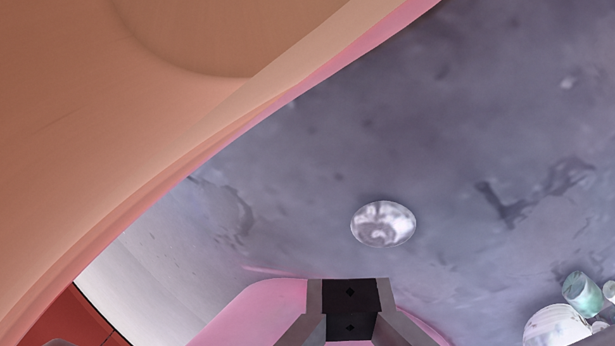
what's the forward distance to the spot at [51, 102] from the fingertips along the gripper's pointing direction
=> ~2.4 centimeters
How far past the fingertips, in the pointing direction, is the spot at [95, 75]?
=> ~5.4 centimeters
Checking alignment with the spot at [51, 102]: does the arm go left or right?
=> left
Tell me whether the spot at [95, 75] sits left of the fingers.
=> yep
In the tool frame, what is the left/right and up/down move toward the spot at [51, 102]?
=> 13.7 centimeters to the left, 7.5 centimeters up
